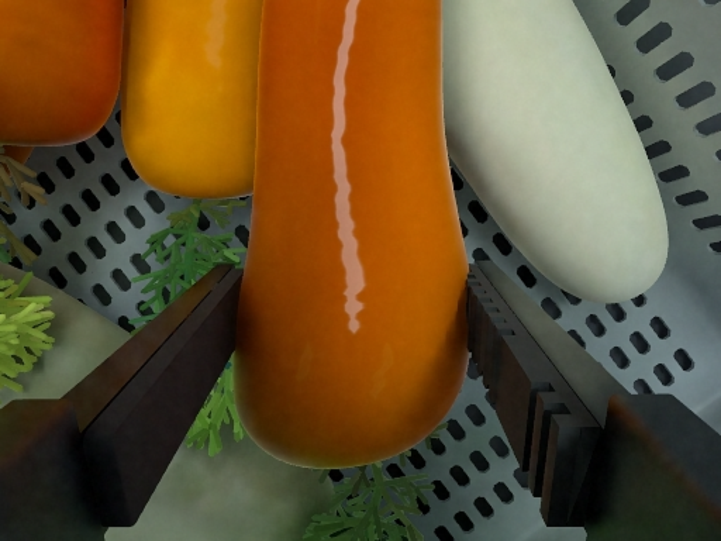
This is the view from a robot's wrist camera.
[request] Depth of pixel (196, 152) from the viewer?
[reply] 9.6 cm
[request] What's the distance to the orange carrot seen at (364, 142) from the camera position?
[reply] 7.5 cm
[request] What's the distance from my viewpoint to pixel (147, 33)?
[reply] 9.1 cm
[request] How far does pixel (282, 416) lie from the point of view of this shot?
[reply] 7.9 cm
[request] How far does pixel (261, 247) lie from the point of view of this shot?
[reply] 8.1 cm
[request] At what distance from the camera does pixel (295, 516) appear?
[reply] 10.7 cm
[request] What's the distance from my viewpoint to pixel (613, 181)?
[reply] 9.8 cm
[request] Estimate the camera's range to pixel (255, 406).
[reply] 8.2 cm
